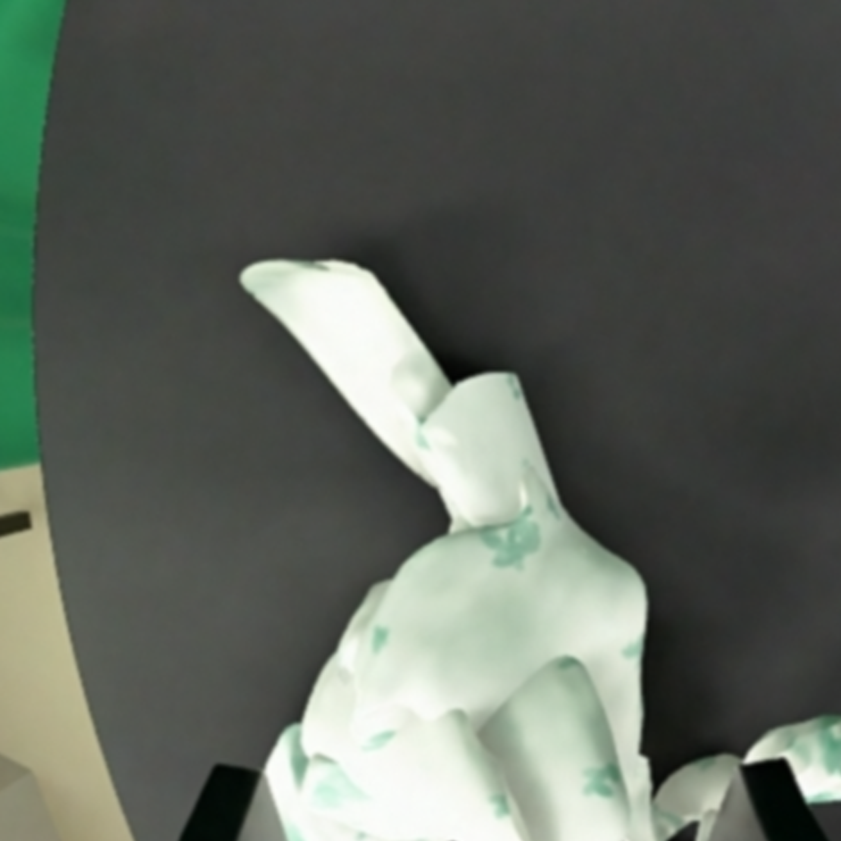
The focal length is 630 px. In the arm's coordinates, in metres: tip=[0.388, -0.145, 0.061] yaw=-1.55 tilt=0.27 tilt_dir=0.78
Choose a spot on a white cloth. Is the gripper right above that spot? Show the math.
White cloth: at (539, 635)
Where the gripper would land: (523, 723)
Gap right in the picture ≈ 0.001 m
Gap up in the picture ≈ 0.013 m
Picture right, in the arm's axes = (cos(yaw), sin(yaw)) = (cos(-1.55), sin(-1.55)) = (0.021, -1.000)
Picture up, in the arm's axes = (-sin(yaw), cos(yaw)) = (1.000, 0.021)
Move = gap right · picture right + gap up · picture up = 0.001 · (0.021, -1.000) + 0.013 · (1.000, 0.021) = (0.013, -0.001) m
Target = tip + move = (0.388, -0.145) + (0.013, -0.001) = (0.401, -0.146) m
Length of the move = √(0.013² + (-0.001)²) = 0.013 m
Lined up (within 0.02 m)? 0.013 < 0.02, so yes
